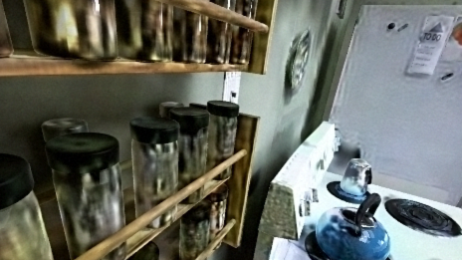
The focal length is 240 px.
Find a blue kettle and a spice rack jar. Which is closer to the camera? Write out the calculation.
Blue kettle: at (352, 237), depth ≈ 61.7 cm
Spice rack jar: at (93, 214), depth ≈ 16.2 cm
Comparison: 16.2 < 61.7
Closer to the camera: spice rack jar
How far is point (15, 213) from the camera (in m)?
0.12
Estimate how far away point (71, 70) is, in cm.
12.7
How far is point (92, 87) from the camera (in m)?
0.23
